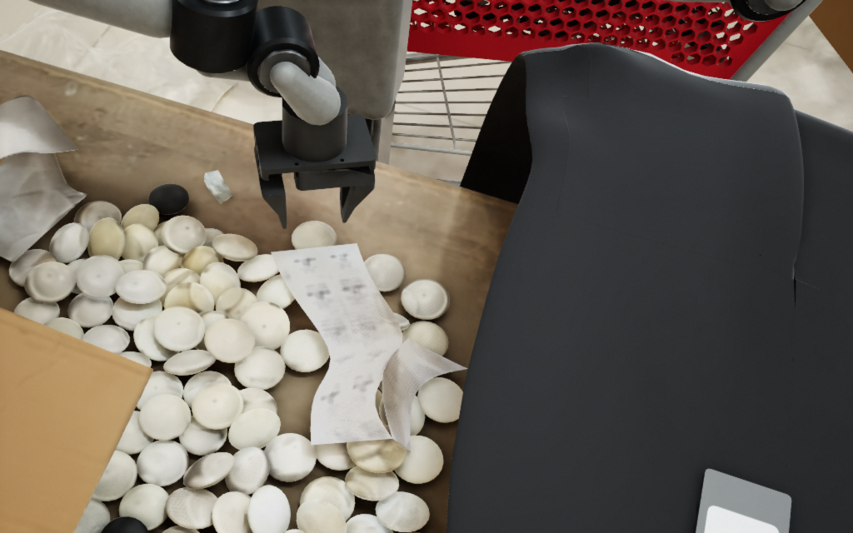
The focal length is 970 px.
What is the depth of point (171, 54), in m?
2.18
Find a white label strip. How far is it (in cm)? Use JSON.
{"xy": [370, 321], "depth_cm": 88.7}
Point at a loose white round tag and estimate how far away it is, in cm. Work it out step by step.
Pixel: (301, 238)
Edge pixels: (291, 236), (334, 232)
Size in pixels = √((334 - 291)² + (236 - 232)²) = 43 px
Actual size ≈ 4.3 cm
Distance from the camera = focal length · actual size / size in pixels = 970 · 4.3 / 43 = 97.0 cm
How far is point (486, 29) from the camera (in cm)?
150.2
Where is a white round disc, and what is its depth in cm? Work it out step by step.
Pixel: (257, 430)
Edge pixels: (229, 429), (279, 427)
Size in pixels = √((279 - 229)² + (429 - 427)²) = 50 px
Actual size ≈ 4.3 cm
Distance from the camera = focal length · actual size / size in pixels = 970 · 4.3 / 50 = 83.4 cm
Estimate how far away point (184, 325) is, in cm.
86.7
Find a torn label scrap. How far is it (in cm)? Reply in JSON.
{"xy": [214, 177], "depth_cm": 102.3}
